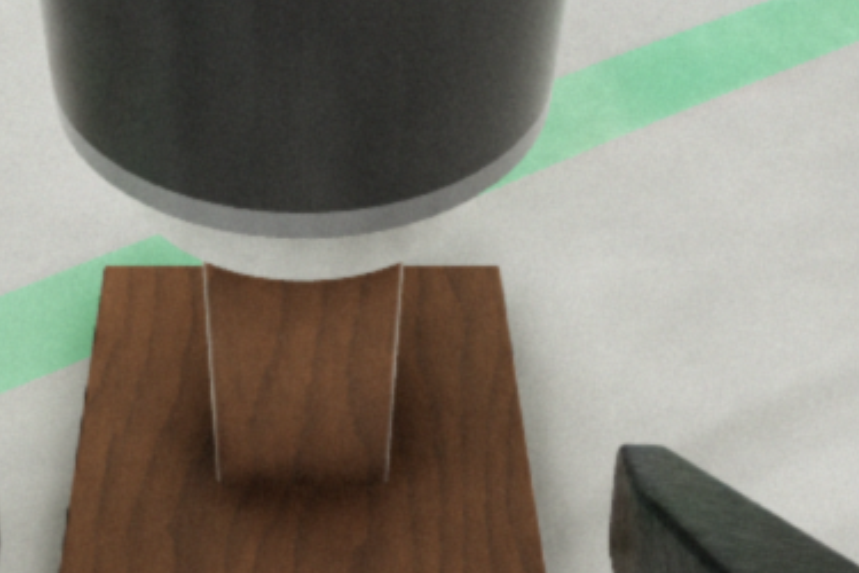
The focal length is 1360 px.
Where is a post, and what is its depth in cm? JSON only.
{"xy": [358, 404], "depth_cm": 16.4}
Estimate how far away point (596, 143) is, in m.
0.239
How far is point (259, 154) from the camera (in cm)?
11.7
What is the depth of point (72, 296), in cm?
21.1
